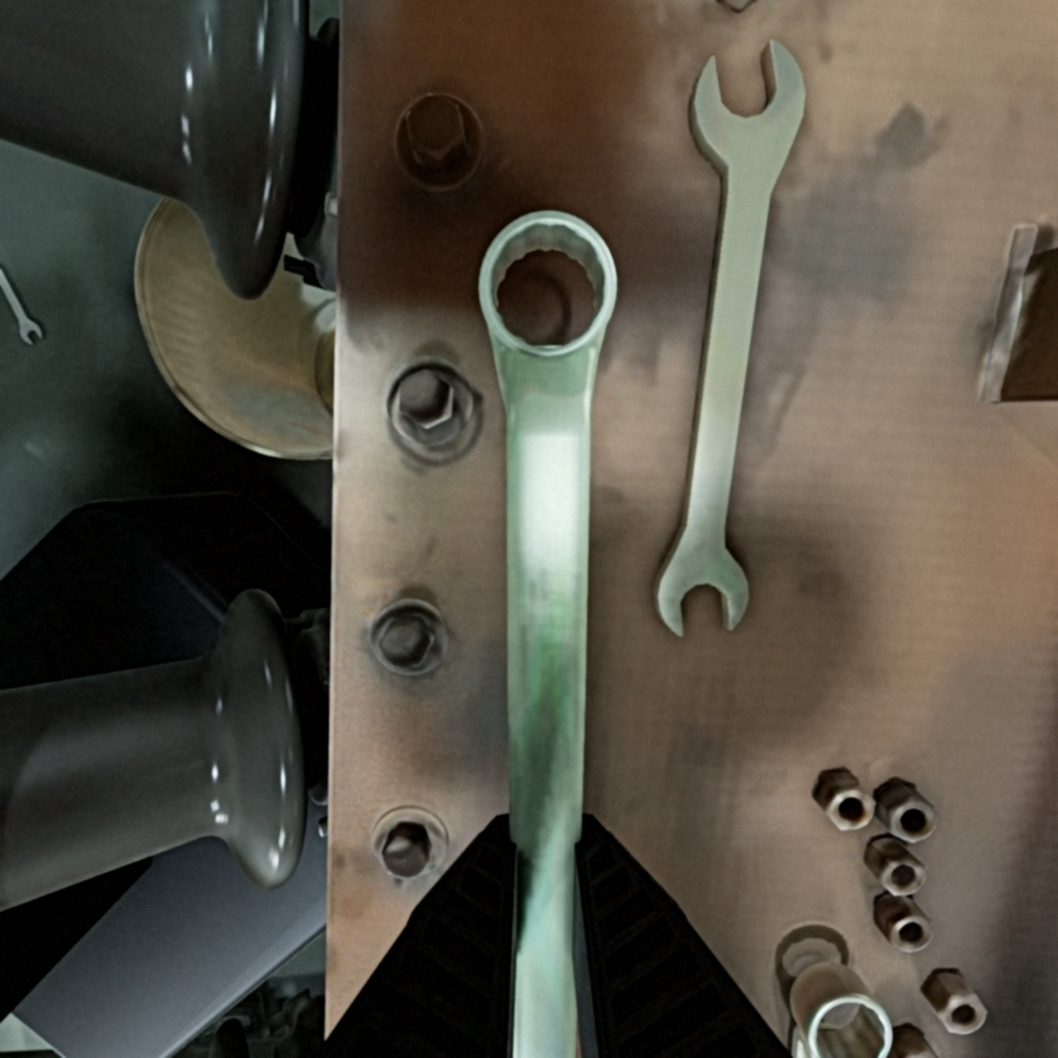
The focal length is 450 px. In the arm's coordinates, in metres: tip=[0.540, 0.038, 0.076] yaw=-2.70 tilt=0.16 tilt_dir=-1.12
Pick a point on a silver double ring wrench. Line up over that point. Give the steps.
Silver double ring wrench: pixel (811, 986)
Going straight down, the gripper lands at: (538, 721)
Offset right in the picture ≈ 0.088 m
Offset up in the picture ≈ -0.084 m
Picture right, in the arm's axes = (cos(yaw), sin(yaw)) = (cos(-2.70), sin(-2.70)) = (-0.904, -0.427)
Picture up, in the arm's axes = (-sin(yaw), cos(yaw)) = (0.427, -0.904)
Move = offset right × picture right + offset up × picture up = 0.088 × (-0.904, -0.427) + (-0.084) × (0.427, -0.904) = (-0.115, 0.038) m
Goal = tip + move = (0.540, 0.038) + (-0.115, 0.038) = (0.425, 0.076) m
Distance to move = √((-0.115)² + 0.038²) = 0.121 m
Already lined up (within 0.02 m)? 0.121 ≥ 0.02, so no
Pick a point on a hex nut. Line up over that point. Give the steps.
Hex nut: pixel (895, 911)
Going straight down, the gripper lands at: (538, 721)
Offset right in the picture ≈ 0.119 m
Offset up in the picture ≈ -0.065 m
Picture right, in the arm's axes = (cos(yaw), sin(yaw)) = (cos(-2.70), sin(-2.70)) = (-0.904, -0.427)
Picture up, in the arm's axes = (-sin(yaw), cos(yaw)) = (0.427, -0.904)
Move = offset right × picture right + offset up × picture up = 0.119 × (-0.904, -0.427) + (-0.065) × (0.427, -0.904) = (-0.135, 0.008) m
Goal = tip + move = (0.540, 0.038) + (-0.135, 0.008) = (0.405, 0.046) m
Distance to move = √((-0.135)² + 0.008²) = 0.135 m
Already lined up (within 0.02 m)? 0.135 ≥ 0.02, so no
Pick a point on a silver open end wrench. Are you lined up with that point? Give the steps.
Silver open end wrench: pixel (741, 231)
Going straight down, the gripper lands at: (538, 721)
Offset right in the picture ≈ 0.054 m
Offset up in the picture ≈ 0.146 m
Picture right, in the arm's axes = (cos(yaw), sin(yaw)) = (cos(-2.70), sin(-2.70)) = (-0.904, -0.427)
Picture up, in the arm's axes = (-sin(yaw), cos(yaw)) = (0.427, -0.904)
Move = offset right × picture right + offset up × picture up = 0.054 × (-0.904, -0.427) + 0.146 × (0.427, -0.904) = (0.014, -0.155) m
Goal = tip + move = (0.540, 0.038) + (0.014, -0.155) = (0.554, -0.117) m
Distance to move = √(0.014² + (-0.155)²) = 0.156 m
Lined up (within 0.02 m)? 0.156 ≥ 0.02, so no
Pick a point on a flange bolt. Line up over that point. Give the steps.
Flange bolt: pixel (410, 859)
Going straight down, the gripper lands at: (538, 721)
Offset right in the picture ≈ -0.041 m
Offset up in the picture ≈ -0.043 m
Picture right, in the arm's axes = (cos(yaw), sin(yaw)) = (cos(-2.70), sin(-2.70)) = (-0.904, -0.427)
Picture up, in the arm's axes = (-sin(yaw), cos(yaw)) = (0.427, -0.904)
Move = offset right × picture right + offset up × picture up = -0.041 × (-0.904, -0.427) + (-0.043) × (0.427, -0.904) = (0.019, 0.056) m
Goal = tip + move = (0.540, 0.038) + (0.019, 0.056) = (0.559, 0.094) m
Distance to move = √(0.019² + 0.056²) = 0.059 m
Already lined up (within 0.02 m)? 0.059 ≥ 0.02, so no
